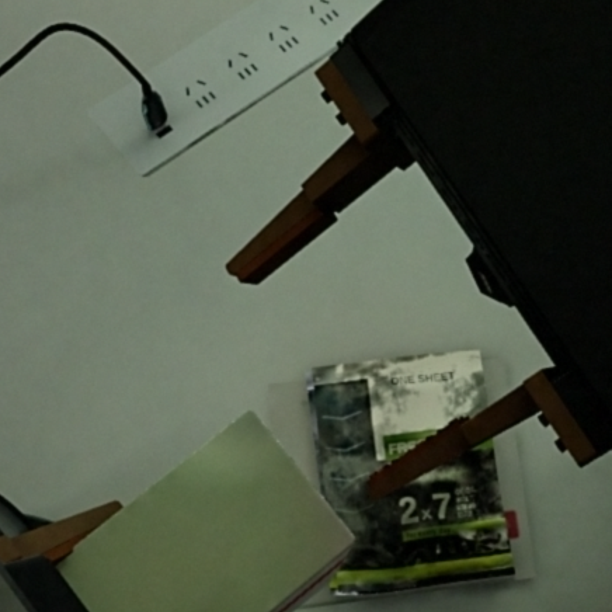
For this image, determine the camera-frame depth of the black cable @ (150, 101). The black cable @ (150, 101) sits about 67.4 cm away.
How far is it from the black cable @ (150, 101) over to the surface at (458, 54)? Straight line: 47.3 cm.
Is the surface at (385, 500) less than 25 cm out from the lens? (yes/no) no
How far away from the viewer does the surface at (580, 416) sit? Depth: 22.0 cm.
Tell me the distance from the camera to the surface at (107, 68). Depth: 72.6 cm.
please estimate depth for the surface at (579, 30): About 22.0 cm from the camera.
